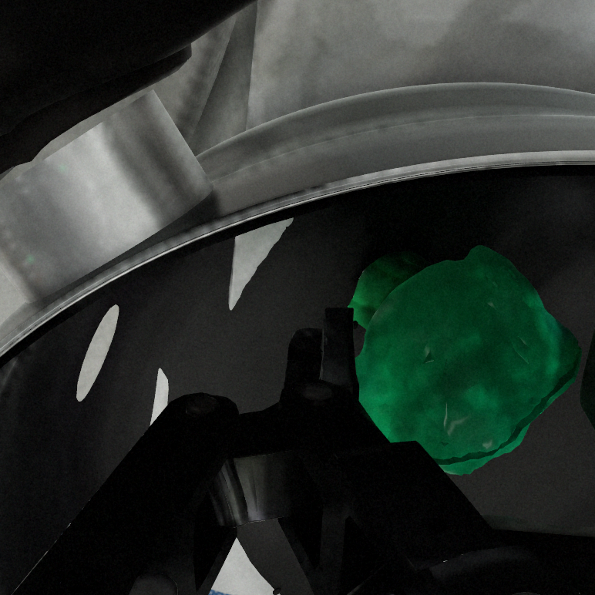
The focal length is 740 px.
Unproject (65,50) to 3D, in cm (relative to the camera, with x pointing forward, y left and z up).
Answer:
(8.6, 2.7, 2.8)

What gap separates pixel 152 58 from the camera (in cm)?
9.4

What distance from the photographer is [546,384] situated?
0.531ft

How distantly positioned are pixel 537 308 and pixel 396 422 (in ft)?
0.128

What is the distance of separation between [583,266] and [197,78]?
4.42 inches

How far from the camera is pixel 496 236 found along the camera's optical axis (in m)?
0.200

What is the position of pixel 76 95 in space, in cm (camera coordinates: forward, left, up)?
(9.4, 2.8, 2.5)

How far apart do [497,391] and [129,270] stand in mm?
86

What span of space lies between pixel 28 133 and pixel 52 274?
2.0 cm

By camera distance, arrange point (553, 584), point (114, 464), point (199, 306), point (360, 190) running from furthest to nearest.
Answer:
point (114, 464) → point (199, 306) → point (360, 190) → point (553, 584)

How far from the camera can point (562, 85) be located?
0.601ft

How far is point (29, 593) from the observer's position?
0.078 m

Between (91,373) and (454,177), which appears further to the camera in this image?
(91,373)

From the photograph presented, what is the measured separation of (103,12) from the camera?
8.5cm

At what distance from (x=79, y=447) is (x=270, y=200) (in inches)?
6.14

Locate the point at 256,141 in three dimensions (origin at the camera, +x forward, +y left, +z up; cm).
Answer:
(14.3, 0.8, 3.0)

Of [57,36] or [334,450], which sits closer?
[57,36]

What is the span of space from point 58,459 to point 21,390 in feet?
0.125

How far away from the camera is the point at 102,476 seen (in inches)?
9.08

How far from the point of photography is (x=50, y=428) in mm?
210

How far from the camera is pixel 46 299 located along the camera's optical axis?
106mm

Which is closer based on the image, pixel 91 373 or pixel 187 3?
pixel 187 3

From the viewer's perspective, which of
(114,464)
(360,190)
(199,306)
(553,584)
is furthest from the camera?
(114,464)
